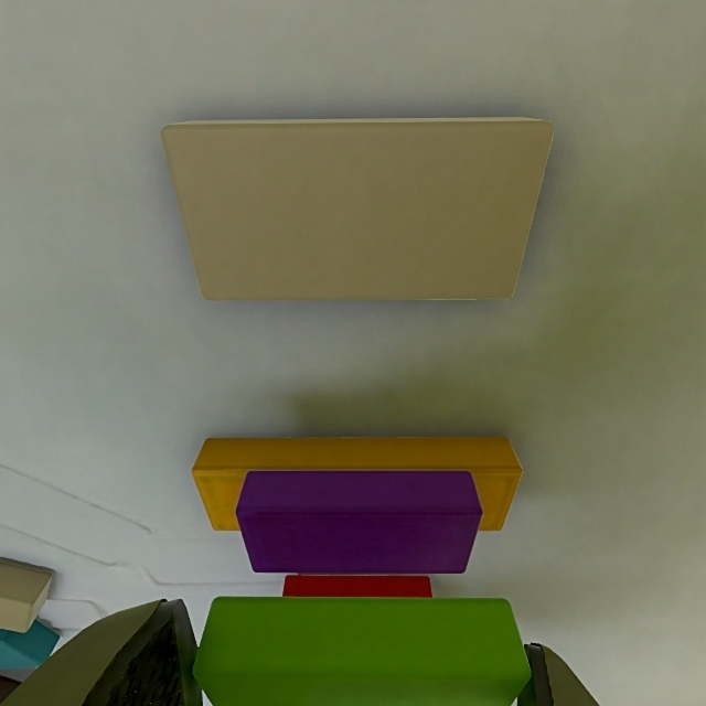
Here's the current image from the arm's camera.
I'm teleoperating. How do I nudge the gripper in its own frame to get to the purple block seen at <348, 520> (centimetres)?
Left: 0.3 centimetres, then up: 1.9 centimetres, then forward: 1.5 centimetres

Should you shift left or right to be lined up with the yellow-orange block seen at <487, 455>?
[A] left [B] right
B

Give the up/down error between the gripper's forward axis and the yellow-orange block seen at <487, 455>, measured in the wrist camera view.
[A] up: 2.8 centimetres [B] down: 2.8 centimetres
A

